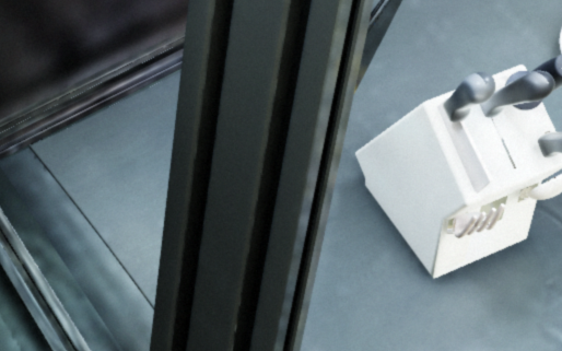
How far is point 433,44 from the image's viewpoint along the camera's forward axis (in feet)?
2.521

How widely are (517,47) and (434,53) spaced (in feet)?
0.219

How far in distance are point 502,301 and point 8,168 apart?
371mm

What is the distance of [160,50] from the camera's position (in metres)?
0.756

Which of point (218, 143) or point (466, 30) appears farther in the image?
point (466, 30)

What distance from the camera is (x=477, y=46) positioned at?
76.5 centimetres

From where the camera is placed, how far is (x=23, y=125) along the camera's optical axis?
2.305 ft

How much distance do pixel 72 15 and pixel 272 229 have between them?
49.7 cm

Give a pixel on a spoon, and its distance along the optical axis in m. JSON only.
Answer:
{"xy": [551, 191], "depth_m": 0.542}

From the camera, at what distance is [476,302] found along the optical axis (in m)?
0.610

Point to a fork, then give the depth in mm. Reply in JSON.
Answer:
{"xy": [480, 223], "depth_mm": 526}

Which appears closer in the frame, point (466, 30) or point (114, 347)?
point (114, 347)

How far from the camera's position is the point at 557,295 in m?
0.611

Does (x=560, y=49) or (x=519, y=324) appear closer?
(x=519, y=324)

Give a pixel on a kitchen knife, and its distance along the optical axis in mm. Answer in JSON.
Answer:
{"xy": [536, 81], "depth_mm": 490}

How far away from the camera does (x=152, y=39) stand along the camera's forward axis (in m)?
0.761

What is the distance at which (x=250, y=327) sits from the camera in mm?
261

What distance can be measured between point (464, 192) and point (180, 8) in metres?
0.323

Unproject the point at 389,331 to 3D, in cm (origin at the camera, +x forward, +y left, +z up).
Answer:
(59.8, -6.9, -9.9)

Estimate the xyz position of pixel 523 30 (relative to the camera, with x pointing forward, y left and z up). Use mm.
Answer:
(775, -199, 120)
